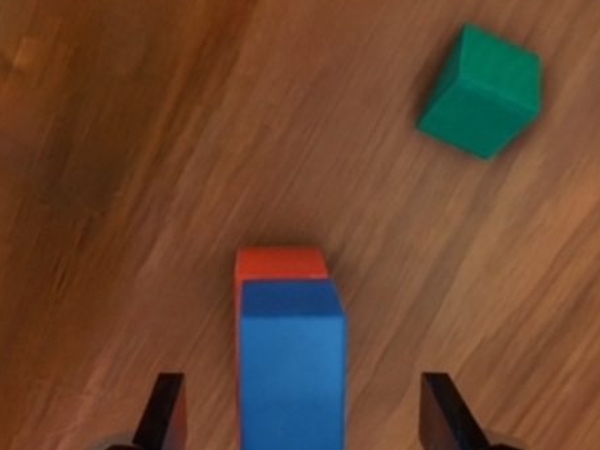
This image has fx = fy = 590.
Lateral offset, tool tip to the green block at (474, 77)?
right by 54 mm
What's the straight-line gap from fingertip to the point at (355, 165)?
around 77 mm
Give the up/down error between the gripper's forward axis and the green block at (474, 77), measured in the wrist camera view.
up by 92 mm
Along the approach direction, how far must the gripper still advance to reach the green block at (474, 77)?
around 22 mm
